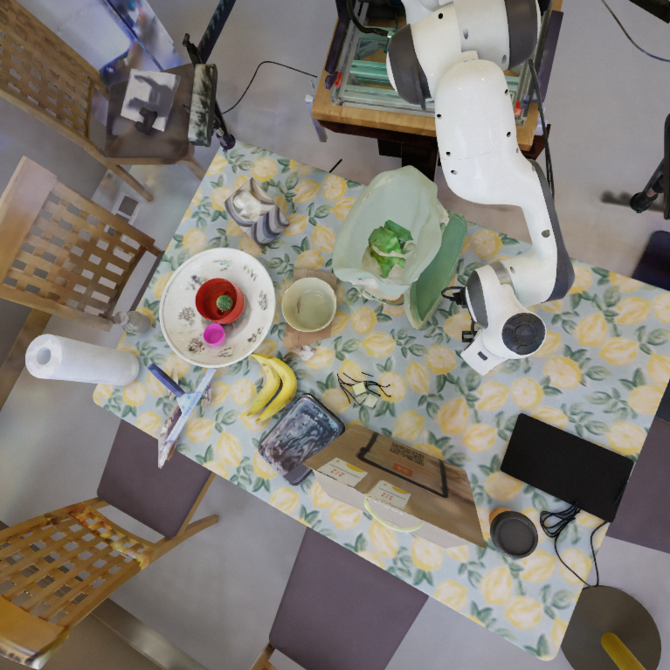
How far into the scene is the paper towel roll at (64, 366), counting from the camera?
Around 954 millimeters
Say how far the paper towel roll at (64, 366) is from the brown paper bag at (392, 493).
Around 780 millimeters
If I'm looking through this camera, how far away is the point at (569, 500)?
Around 958 millimeters
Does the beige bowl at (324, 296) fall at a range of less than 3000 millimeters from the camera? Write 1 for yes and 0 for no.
1
